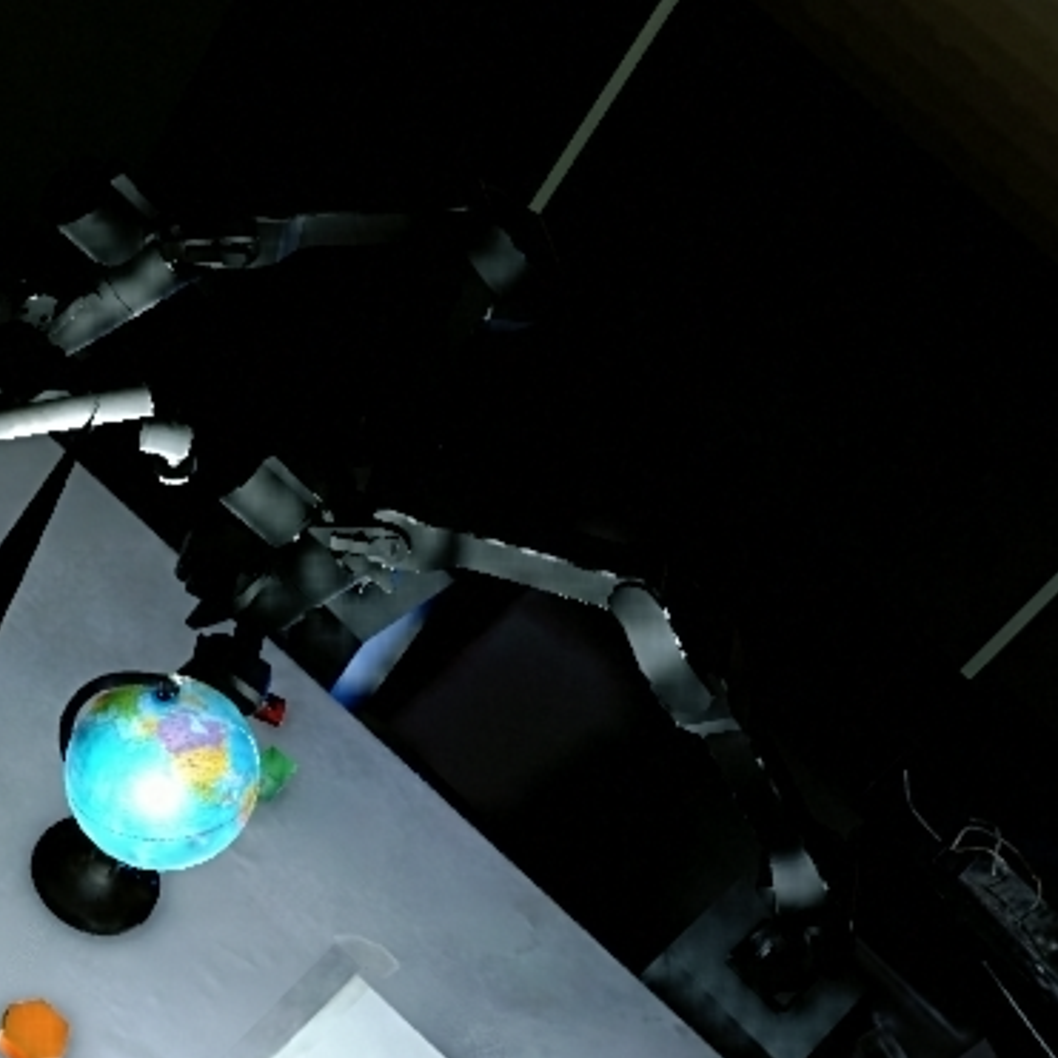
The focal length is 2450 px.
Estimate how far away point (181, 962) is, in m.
1.836
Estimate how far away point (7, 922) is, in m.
1.800
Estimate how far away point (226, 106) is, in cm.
376.0
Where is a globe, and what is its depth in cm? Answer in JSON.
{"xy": [183, 745], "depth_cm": 169.1}
